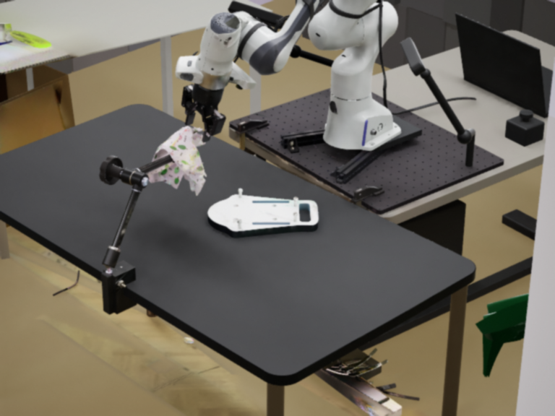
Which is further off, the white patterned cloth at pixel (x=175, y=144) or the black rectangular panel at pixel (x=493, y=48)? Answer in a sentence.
Looking at the white patterned cloth at pixel (x=175, y=144) and the black rectangular panel at pixel (x=493, y=48), the one further back is the black rectangular panel.
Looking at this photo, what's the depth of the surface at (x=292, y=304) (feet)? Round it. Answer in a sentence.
The surface at (x=292, y=304) lies at roughly 11 ft from the camera.
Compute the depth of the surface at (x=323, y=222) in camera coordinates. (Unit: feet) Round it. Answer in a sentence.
From the look of it, the surface at (x=323, y=222) is 13 ft from the camera.
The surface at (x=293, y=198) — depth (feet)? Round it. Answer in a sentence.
In this image, the depth of the surface at (x=293, y=198) is roughly 13 ft.
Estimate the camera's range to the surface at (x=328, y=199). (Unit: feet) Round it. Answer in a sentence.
Along the camera's viewing axis, the surface at (x=328, y=199) is 13 ft out.
